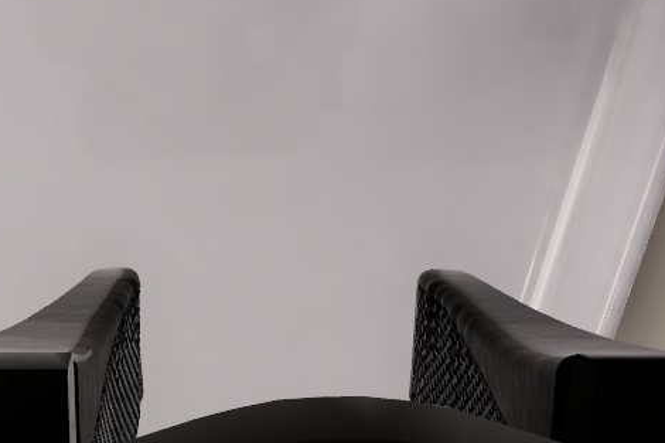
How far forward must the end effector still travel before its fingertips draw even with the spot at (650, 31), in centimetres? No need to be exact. 5
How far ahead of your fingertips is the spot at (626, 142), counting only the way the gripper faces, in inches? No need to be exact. 2
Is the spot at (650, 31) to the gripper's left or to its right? right
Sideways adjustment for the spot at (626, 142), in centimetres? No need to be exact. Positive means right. +7
